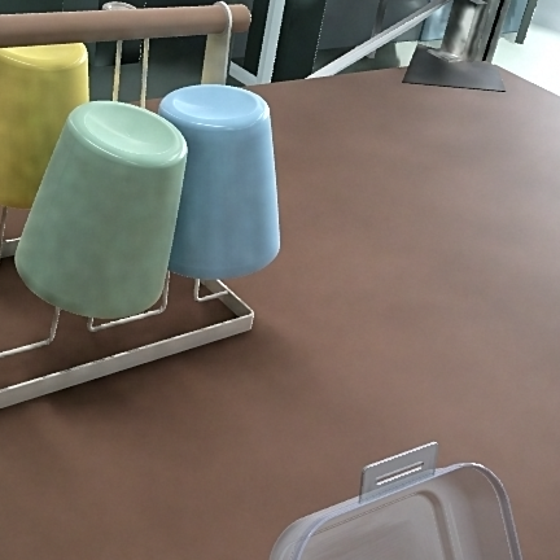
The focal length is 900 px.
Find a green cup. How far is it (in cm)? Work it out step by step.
Pixel: (70, 227)
Edge pixels: (74, 313), (143, 109)
Apparent size = sqrt((143 - 74)**2 + (313 - 109)**2) = 215 px
Actual size ~ 10.4 cm
Depth = focal length * actual size / apparent size = 900 * 10.4 / 215 = 43.5 cm
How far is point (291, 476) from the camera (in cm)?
47.0
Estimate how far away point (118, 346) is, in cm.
53.2
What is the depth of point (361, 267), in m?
0.663
